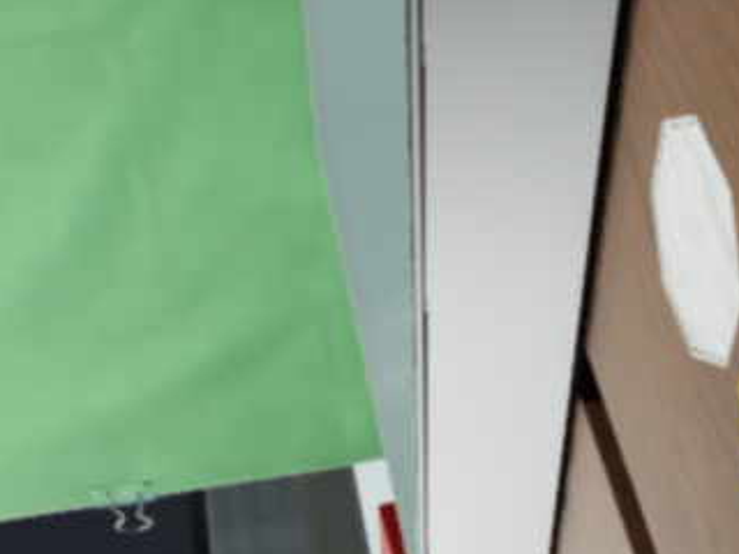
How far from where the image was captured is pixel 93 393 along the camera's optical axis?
26.13 inches

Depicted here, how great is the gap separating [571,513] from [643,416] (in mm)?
67

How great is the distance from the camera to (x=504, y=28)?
0.19 m

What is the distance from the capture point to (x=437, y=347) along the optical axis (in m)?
0.26

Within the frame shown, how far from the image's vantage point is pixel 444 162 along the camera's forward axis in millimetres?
219

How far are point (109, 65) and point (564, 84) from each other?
353 millimetres

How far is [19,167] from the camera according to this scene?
55.0 cm

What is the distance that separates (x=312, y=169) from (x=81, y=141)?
0.307 feet

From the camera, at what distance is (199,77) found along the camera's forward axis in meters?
0.53

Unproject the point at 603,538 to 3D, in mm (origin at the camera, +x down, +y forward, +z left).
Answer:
(46, 241, -41)

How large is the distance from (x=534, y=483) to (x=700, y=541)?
0.09 m

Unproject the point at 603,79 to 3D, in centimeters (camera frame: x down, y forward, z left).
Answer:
(-2.6, 18.6, -3.1)

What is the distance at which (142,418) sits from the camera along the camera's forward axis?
68.6 cm

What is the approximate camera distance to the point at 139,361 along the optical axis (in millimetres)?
652

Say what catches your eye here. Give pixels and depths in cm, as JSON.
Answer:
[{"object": "grey box", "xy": [423, 42], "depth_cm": 20.4}]
